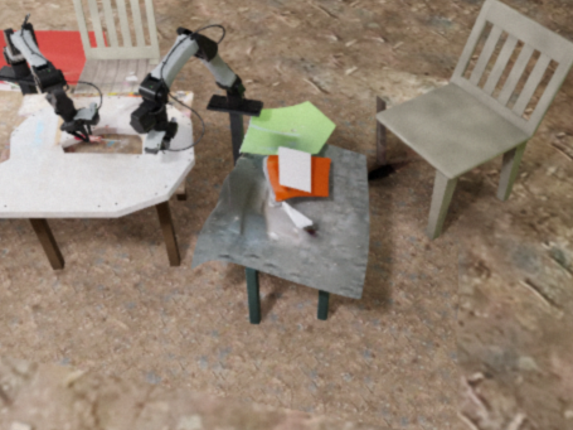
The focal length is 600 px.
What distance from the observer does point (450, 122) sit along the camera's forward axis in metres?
2.592

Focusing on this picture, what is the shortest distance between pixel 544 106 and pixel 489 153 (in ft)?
1.012

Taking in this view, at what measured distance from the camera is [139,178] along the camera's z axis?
2091mm

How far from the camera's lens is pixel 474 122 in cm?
259.4

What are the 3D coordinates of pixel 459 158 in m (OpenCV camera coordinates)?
(0.711, -0.234, 2.430)

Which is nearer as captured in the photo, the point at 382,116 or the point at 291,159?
the point at 291,159

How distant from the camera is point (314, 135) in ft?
8.093

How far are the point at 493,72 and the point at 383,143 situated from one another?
1.936ft

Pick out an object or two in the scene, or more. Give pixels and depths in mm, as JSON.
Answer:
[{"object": "grey chair", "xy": [472, 121], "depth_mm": 2600}]

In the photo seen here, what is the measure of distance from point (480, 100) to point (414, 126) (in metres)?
0.388

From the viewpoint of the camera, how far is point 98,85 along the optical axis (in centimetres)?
267.7

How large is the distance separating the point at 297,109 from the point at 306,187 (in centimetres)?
51.6

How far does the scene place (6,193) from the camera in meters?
2.043

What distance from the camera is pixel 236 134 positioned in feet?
8.109

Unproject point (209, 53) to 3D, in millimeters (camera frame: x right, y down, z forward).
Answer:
(-255, -539, 2027)

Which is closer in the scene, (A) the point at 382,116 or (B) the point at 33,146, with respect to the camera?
(B) the point at 33,146

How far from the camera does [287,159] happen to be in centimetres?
228.7

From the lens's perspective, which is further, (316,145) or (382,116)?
(382,116)
